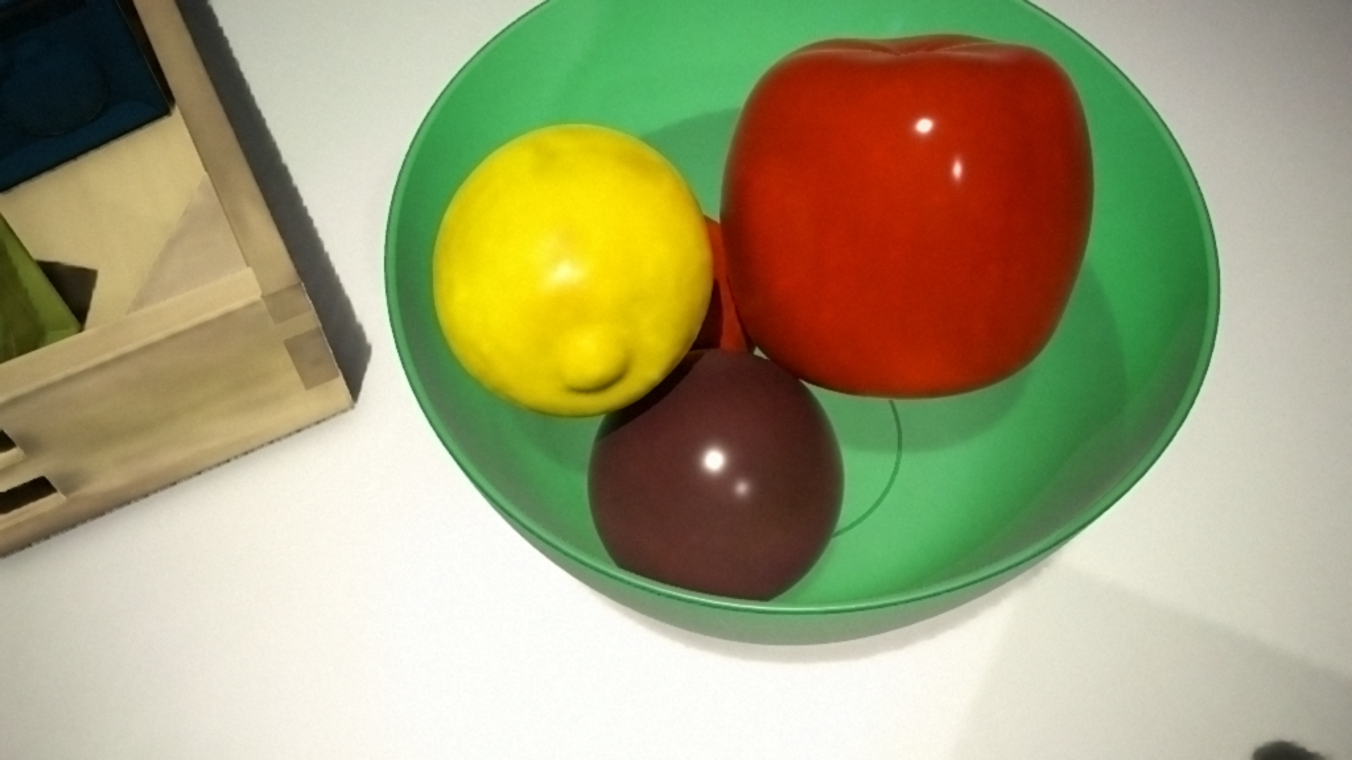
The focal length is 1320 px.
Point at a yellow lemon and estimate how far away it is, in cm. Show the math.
Location: (538, 300)
Opposite edges: (508, 400), (638, 140)
Apparent size = sqrt((638 - 508)^2 + (400 - 140)^2) = 291 px
Physical size: about 5.4 cm
Distance = focal length * physical size / apparent size = 1320 * 5.4 / 291 = 24.5 cm
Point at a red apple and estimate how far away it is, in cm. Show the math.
Location: (868, 222)
Opposite edges: (719, 216), (1091, 216)
Apparent size = 1091 - 719 = 372 px
Physical size: about 7.1 cm
Distance = focal length * physical size / apparent size = 1320 * 7.1 / 372 = 25.2 cm
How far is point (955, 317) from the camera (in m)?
0.243
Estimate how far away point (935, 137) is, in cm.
23.2
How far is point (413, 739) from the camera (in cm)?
27.8
